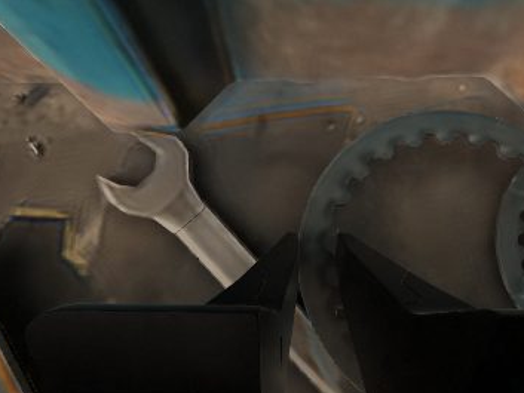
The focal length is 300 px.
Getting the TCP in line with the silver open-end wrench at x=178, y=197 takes 6.0 cm left and 0.5 cm up.
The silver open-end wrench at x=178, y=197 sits 14.1 cm from the camera.
